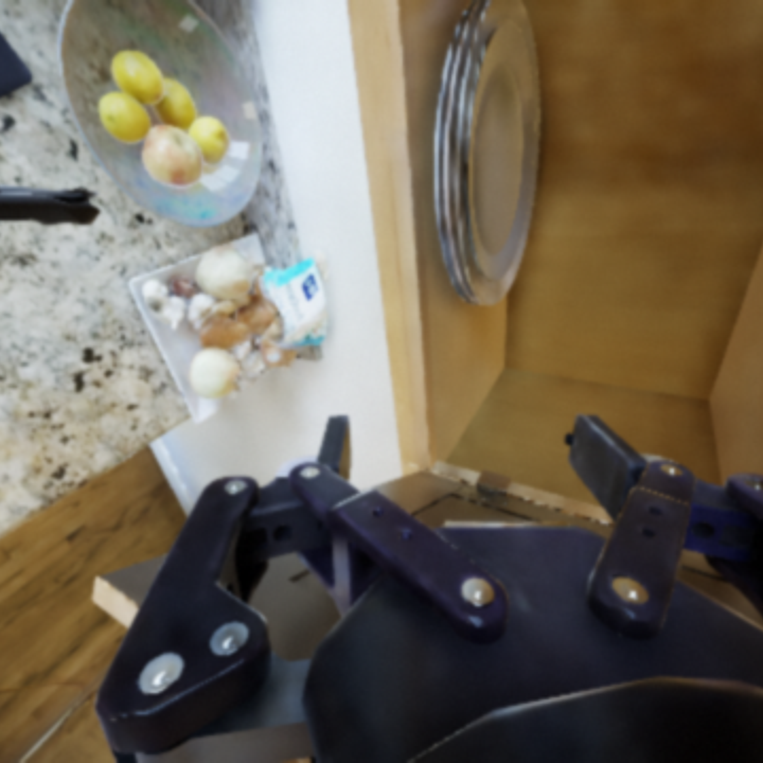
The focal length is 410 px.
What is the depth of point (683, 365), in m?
0.572
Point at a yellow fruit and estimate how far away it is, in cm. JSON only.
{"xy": [123, 113], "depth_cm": 54.0}
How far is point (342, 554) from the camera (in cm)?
9.4
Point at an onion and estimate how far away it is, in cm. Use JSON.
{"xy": [208, 376], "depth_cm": 69.6}
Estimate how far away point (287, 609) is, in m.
0.176
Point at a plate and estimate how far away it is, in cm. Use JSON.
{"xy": [509, 140], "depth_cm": 41.7}
